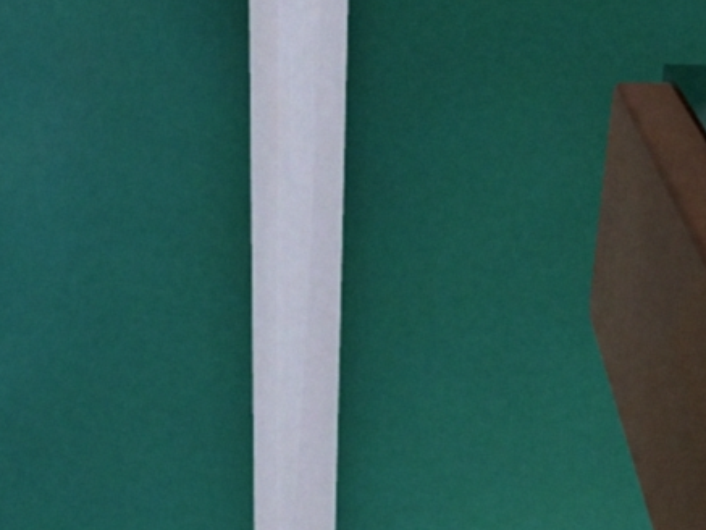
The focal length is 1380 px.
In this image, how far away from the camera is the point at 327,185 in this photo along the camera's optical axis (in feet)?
0.39

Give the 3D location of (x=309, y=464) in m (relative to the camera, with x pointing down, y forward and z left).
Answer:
(0.019, 0.130, 0.004)

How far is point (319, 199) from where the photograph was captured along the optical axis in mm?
118

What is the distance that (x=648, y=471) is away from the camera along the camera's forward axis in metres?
0.07

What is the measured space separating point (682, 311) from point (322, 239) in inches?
2.50

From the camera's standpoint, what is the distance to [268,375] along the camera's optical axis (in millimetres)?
126

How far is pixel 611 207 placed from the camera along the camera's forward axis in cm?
7.7

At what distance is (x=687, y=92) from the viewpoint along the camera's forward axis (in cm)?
7.3

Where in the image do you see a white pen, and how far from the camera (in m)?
(302, 265), 0.120 m

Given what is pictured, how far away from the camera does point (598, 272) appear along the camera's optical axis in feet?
0.26

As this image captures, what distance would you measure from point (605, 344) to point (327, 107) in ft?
0.15

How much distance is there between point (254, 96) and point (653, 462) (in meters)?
0.06

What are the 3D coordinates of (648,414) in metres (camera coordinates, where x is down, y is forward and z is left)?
(0.007, 0.065, -0.014)

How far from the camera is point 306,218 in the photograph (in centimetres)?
11.9
